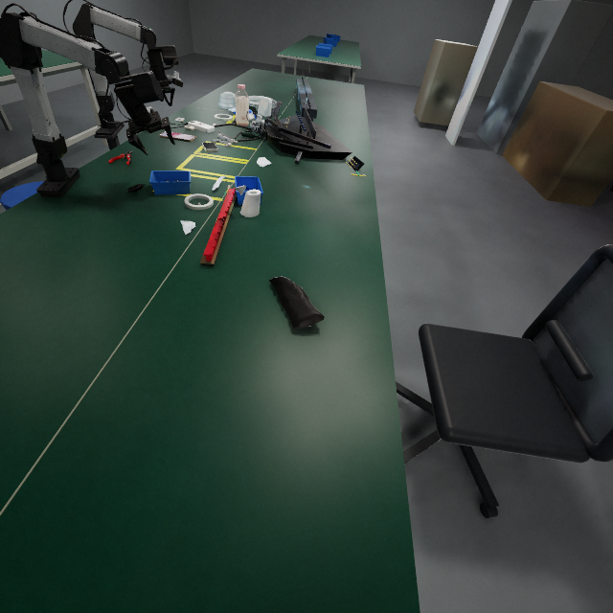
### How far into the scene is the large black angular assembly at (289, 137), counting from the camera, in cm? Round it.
About 164 cm.

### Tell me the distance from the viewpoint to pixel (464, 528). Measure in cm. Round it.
About 116 cm.

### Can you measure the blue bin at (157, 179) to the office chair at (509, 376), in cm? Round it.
About 149 cm.

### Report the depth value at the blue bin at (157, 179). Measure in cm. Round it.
About 124 cm.

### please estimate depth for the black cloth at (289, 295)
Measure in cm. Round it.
About 82 cm.

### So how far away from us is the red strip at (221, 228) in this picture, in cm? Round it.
About 101 cm.

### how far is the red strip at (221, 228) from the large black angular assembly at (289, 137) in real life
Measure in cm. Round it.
About 90 cm.

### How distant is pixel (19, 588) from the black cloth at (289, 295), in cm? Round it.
About 65 cm.

